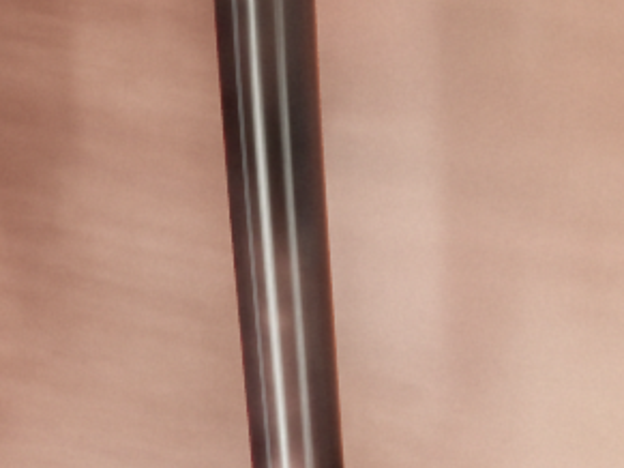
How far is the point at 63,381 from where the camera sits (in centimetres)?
22.0

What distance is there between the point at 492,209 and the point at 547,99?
13mm

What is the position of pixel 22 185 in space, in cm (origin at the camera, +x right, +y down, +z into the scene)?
(-3.0, -0.5, 21.1)

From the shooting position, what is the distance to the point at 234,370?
214 millimetres

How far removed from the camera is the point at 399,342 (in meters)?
0.207

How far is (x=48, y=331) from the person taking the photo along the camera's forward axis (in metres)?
0.218

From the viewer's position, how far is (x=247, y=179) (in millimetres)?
158

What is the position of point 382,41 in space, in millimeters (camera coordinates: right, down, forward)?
(7, -19, 194)

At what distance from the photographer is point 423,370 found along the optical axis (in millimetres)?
208

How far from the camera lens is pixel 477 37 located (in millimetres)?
191

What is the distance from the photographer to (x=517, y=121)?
19.4 cm

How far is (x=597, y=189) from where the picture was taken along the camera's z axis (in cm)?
19.4

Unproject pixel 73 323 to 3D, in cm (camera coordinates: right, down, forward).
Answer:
(-2.6, 1.0, 21.6)

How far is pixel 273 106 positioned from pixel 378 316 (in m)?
0.056
